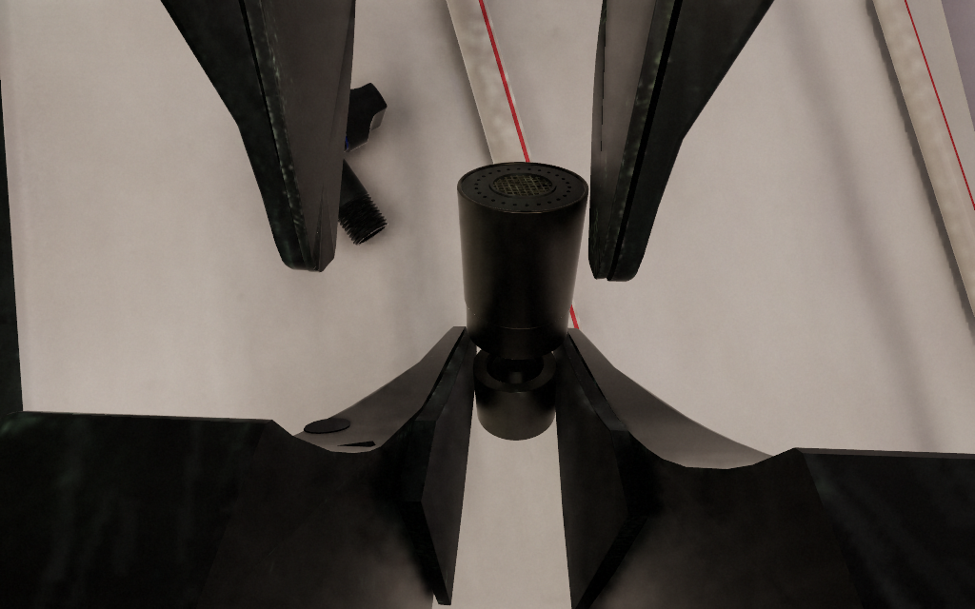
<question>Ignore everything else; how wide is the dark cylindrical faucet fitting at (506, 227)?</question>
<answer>2.6 centimetres</answer>
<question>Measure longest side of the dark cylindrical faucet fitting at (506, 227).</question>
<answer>7.4 centimetres</answer>
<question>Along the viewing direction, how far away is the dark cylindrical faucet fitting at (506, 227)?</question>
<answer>10.1 centimetres</answer>
